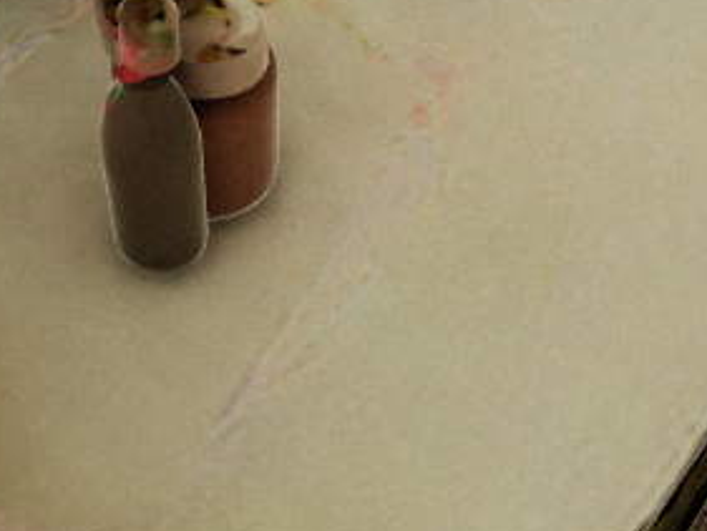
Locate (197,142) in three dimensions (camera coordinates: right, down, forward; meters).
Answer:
(-0.061, -0.048, 0.489)

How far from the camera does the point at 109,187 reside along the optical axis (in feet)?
1.638

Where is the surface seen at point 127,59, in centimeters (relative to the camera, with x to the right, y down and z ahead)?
(-8.3, -7.6, 45.9)

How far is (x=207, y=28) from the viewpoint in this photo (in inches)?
19.48

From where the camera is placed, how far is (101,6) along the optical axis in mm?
495

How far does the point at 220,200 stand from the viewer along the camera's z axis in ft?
1.763

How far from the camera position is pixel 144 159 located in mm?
476

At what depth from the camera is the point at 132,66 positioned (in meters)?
0.460

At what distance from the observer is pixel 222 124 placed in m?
0.504

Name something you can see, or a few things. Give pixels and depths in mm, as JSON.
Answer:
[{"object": "small brown bottle", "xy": [137, 142], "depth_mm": 472}]

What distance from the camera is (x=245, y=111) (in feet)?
1.662
